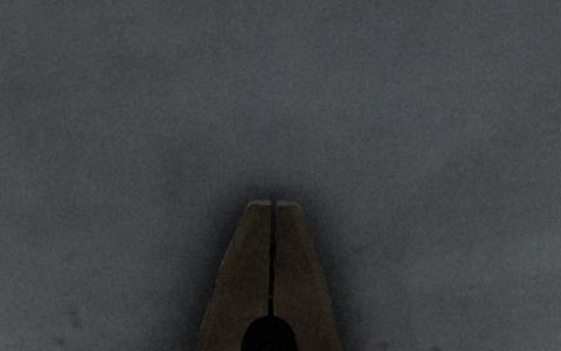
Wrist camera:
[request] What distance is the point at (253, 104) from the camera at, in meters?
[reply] 0.107 meters
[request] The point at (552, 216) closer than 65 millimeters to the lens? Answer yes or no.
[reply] No
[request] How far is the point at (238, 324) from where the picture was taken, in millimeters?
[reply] 96 millimeters
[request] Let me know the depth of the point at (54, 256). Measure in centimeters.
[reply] 10.8 centimeters
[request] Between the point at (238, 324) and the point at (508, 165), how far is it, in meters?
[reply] 0.049 meters
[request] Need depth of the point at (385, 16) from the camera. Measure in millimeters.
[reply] 106 millimeters
